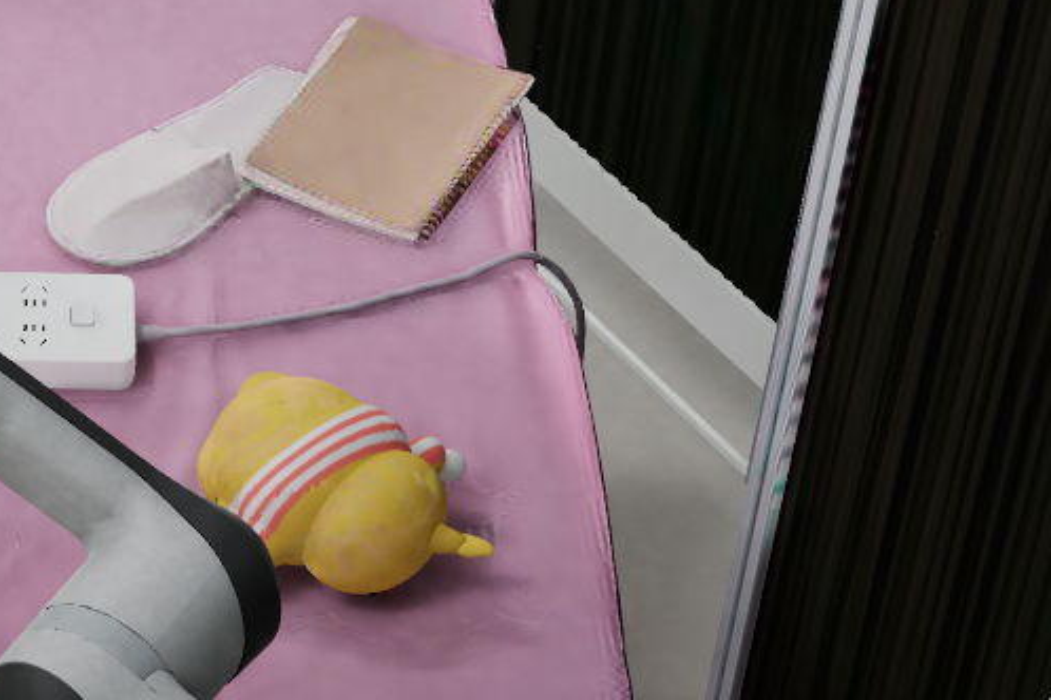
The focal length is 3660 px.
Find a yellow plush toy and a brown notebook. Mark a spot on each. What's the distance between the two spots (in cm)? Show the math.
Yellow plush toy: pixel (288, 464), depth: about 229.9 cm
Brown notebook: pixel (345, 135), depth: about 269.8 cm
Offset across the image: about 20.8 cm
Depth offset = 269.8 - 229.9 = 39.9 cm
Straight-line distance = sqrt(offset across the image^2 + depth offset^2) = sqrt(20.8^2 + 39.9^2) = 45.0 cm
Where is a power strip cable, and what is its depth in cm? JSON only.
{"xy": [281, 321], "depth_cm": 253.2}
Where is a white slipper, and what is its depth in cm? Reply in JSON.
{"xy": [127, 203], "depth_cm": 260.1}
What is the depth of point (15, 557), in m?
2.348
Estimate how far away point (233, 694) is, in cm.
226.4
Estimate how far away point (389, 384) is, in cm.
250.0
